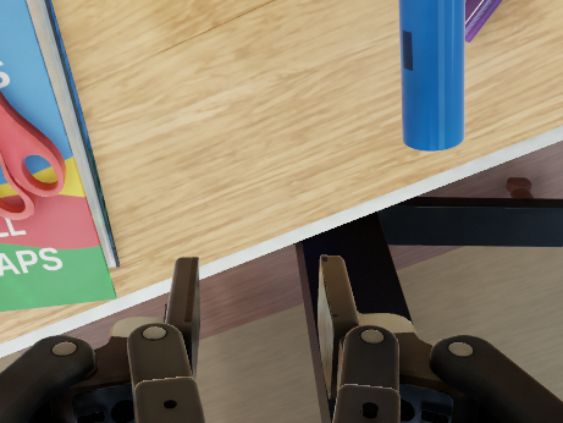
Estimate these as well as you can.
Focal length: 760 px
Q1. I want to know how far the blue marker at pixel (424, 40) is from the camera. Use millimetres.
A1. 211

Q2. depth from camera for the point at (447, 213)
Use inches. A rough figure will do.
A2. 49

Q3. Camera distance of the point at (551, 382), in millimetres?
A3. 1637

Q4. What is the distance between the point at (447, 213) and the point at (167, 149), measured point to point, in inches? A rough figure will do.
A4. 35

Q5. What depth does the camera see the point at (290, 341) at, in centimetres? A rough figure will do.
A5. 152

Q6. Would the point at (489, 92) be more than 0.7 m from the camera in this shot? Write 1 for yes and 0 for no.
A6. 0

